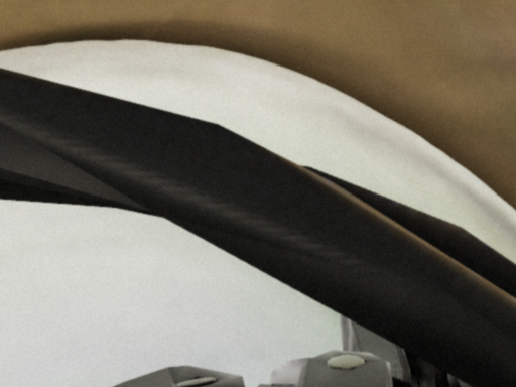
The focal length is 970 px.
Is my end effector aligned on the spot at pixel (176,271) inside 0.02 m?
No

How far in front of the tool tip does the spot at pixel (176,271) sit along the approach axis, ignoring sideways offset?
0.011 m

